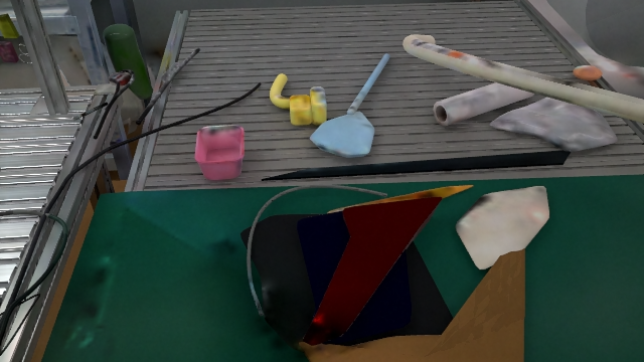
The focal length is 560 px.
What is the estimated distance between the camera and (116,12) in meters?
2.090

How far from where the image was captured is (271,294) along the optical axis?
28.20 inches

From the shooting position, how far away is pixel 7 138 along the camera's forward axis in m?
0.931

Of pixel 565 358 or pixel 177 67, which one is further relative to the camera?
pixel 177 67

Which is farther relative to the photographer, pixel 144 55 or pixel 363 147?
pixel 144 55

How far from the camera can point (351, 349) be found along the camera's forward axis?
25.28 inches

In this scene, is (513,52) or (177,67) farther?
(513,52)

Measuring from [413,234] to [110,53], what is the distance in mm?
1398

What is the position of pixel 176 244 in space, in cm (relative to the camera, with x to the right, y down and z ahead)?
(-20.7, 9.1, 79.4)

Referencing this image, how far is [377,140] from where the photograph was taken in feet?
3.285

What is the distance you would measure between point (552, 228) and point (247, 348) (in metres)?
0.475

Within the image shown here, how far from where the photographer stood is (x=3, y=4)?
5.599 feet

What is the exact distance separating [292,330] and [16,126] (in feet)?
2.074

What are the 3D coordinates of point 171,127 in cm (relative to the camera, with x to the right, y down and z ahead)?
(-28.0, -10.0, 103.5)

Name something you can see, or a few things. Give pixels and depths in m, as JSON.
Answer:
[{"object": "white tube", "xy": [483, 98], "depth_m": 1.034}, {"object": "light blue utensil", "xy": [340, 139], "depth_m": 0.961}, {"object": "grey crumpled sheet", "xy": [534, 119], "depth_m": 1.016}, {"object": "pink basket", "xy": [217, 155], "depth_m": 0.958}, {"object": "yellow toy", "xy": [299, 105], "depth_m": 1.026}]

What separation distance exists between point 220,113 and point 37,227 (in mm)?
419

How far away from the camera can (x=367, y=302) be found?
2.268ft

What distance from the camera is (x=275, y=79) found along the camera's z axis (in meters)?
1.133
